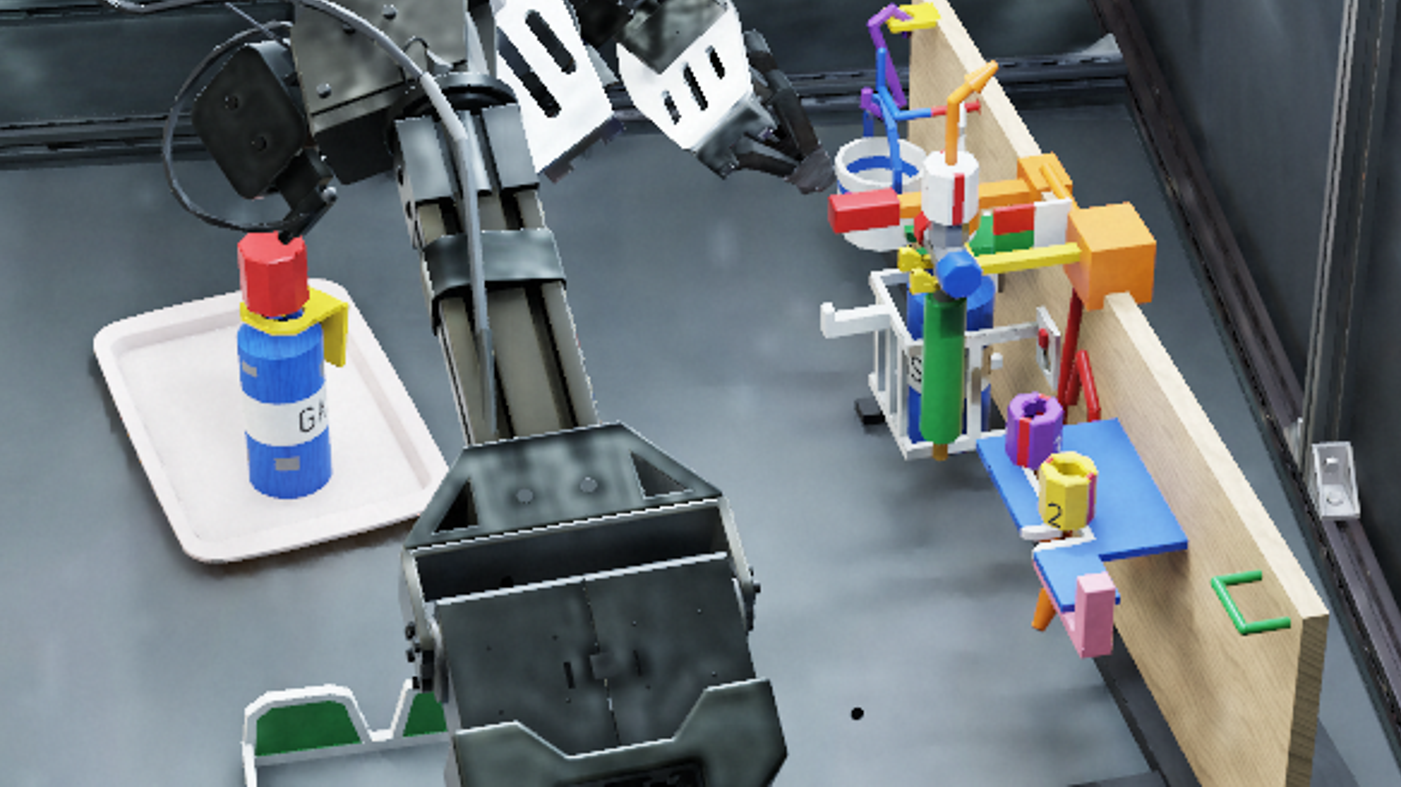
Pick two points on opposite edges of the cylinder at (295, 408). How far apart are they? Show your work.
Real size ≈ 4.4 cm
Edge pixels: (242, 412), (328, 406)
Size in pixels = √((328 - 242)² + (412 - 406)²) = 86 px
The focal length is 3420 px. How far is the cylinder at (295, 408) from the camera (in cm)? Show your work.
Distance = focal length × real size / size in pixels = 3420 × 4.4 / 86 = 175.0 cm
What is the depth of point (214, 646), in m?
1.69
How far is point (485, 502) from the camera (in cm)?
103.5
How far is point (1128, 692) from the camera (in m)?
1.62
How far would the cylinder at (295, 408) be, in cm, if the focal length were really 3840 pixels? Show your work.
Distance = focal length × real size / size in pixels = 3840 × 4.4 / 86 = 196.5 cm
